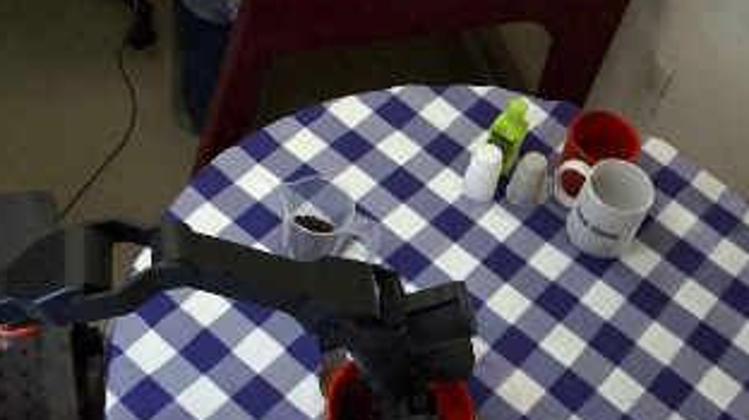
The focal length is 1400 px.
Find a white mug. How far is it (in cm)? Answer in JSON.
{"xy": [601, 229], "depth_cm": 168.3}
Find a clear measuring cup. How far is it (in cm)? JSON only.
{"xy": [342, 217], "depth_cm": 165.2}
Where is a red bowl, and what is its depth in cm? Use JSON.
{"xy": [457, 404], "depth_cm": 151.9}
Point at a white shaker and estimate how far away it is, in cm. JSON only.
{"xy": [481, 169], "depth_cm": 171.9}
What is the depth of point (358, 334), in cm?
129.3
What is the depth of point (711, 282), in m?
1.727
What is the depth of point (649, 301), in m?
1.694
